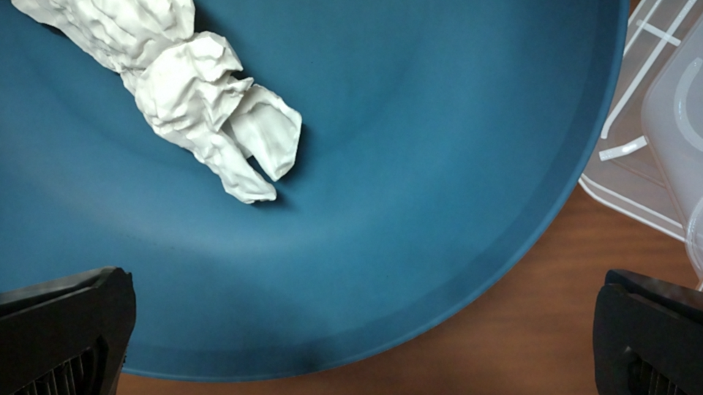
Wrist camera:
**Question:** Range to the crumpled white tissue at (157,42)?
**Answer:** 20 centimetres

**Question:** From the wrist camera, does the crumpled white tissue show up left or right of the gripper?
**Answer:** left

**Question:** Looking at the image, how far left or right of the fingertips is the surface at (91,243)?
**Answer:** 8 centimetres left

**Question:** If the end effector should aim straight at the surface at (352,349), what in-plane move is needed?
**Answer:** 0 centimetres left, then 7 centimetres down

**Question:** 20 centimetres forward along the gripper axis — would that still leave it short of the surface at (91,243)?
**Answer:** no

**Question:** How far forward is the surface at (267,136), measured from the fingertips along where the gripper points?
**Answer:** 11 centimetres

**Question:** How far is the surface at (352,349) in front of your fingers, counting only the gripper's forward direction?
**Answer:** 9 centimetres

